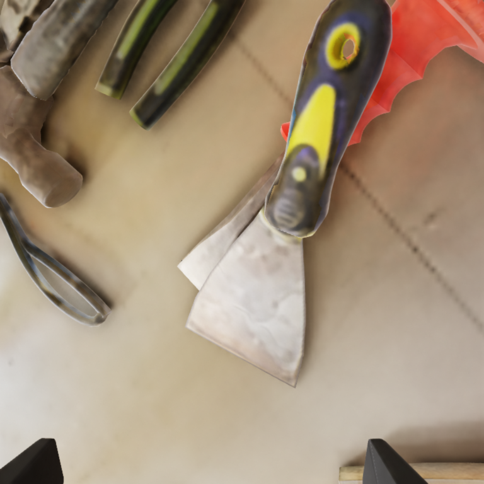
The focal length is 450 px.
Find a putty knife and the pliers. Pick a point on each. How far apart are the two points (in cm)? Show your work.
Putty knife: at (238, 307), depth ≈ 25.8 cm
Pliers: at (210, 38), depth ≈ 23.9 cm
Gap in the image plane ≈ 14.8 cm
Depth gap = 25.8 - 23.9 = 1.9 cm
Distance = √(gap in the image plane² + depth gap²) = √(14.8² + 1.9²) = 14.9 cm
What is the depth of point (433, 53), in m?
0.190
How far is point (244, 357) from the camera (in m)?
0.273
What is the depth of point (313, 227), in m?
0.211
